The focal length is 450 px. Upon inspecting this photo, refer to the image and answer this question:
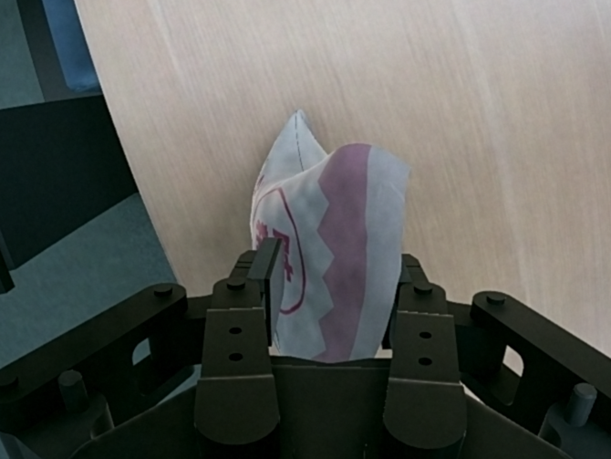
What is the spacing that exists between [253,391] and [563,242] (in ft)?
0.978

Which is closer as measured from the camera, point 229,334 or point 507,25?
point 229,334

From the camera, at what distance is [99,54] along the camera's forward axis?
0.272m

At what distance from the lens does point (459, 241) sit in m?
0.297

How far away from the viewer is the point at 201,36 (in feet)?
0.870

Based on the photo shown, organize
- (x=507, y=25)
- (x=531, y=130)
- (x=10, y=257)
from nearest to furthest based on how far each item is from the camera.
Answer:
(x=507, y=25), (x=531, y=130), (x=10, y=257)

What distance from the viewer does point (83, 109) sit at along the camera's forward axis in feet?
1.593

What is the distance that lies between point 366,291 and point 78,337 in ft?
0.236

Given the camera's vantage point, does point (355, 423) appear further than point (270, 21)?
No

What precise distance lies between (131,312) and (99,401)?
25 mm

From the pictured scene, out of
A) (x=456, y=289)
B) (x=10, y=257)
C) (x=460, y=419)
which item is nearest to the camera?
(x=460, y=419)

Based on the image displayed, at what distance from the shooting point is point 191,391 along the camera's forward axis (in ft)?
0.250

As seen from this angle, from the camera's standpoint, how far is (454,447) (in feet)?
0.177

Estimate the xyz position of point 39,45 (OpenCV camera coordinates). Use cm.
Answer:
(-64.6, -43.8, 90.2)

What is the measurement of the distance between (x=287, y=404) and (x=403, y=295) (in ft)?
0.159

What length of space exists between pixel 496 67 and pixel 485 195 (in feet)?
0.279

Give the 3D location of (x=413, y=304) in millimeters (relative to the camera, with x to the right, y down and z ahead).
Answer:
(26, 18, 107)

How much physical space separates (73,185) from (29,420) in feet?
1.429

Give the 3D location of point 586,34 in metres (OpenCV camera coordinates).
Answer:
(0.189, -0.128, 0.243)

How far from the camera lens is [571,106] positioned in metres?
0.260

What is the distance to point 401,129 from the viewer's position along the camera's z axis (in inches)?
10.85

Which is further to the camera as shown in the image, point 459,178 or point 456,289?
point 456,289

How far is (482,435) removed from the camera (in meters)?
0.065
